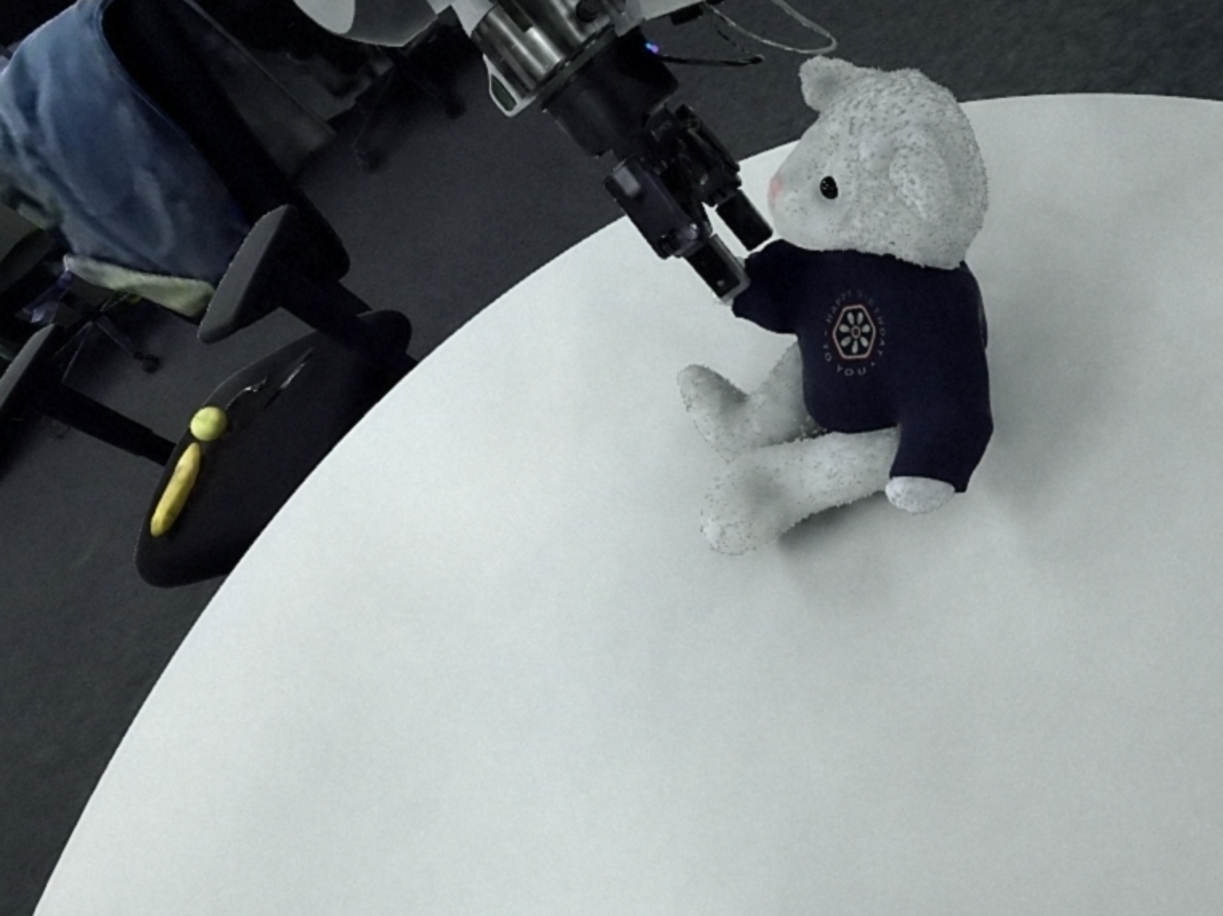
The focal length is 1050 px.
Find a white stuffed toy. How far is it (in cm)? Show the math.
Pixel: (880, 324)
Endpoints: (833, 58), (836, 505)
Size in the image = √((836 − 833)² + (505 − 58)²) = 447 px
Real size ≈ 26.1 cm
Depth = focal length × real size ÷ size in the image = 1050 × 26.1 ÷ 447 = 61.3 cm
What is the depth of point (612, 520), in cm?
75.5
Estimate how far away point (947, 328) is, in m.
0.563
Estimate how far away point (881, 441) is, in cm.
60.3
